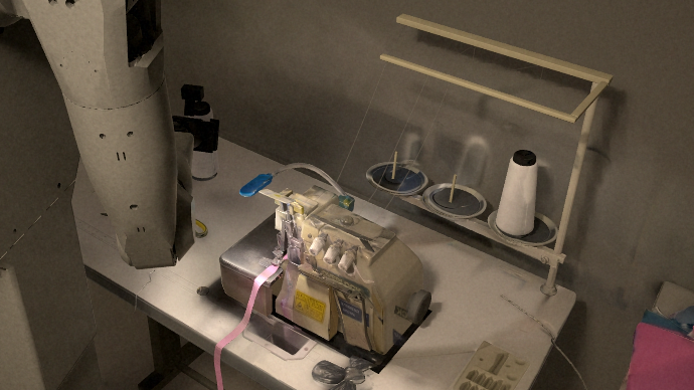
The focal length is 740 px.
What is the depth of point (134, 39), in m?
0.775
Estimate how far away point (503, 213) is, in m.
1.475
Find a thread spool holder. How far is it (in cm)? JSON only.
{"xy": [452, 203], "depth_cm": 158.4}
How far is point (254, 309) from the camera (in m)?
1.424
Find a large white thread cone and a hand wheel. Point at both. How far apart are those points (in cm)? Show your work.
Large white thread cone: at (513, 198), depth ≈ 143.8 cm
Hand wheel: at (417, 306), depth ≈ 134.3 cm
Gap across the image ≈ 28.0 cm
Depth gap = 143.8 − 134.3 = 9.5 cm
Total distance = √(gap across the image² + depth gap²) = √(28.0² + 9.5²) = 29.6 cm
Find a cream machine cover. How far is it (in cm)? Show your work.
Position in the image: (293, 301)
Edge pixels: (281, 286), (366, 329)
Apparent size = √((366 − 281)² + (329 − 286)²) = 95 px
Real size ≈ 18.6 cm
Distance = focal length × real size / apparent size = 740 × 18.6 / 95 = 144.9 cm
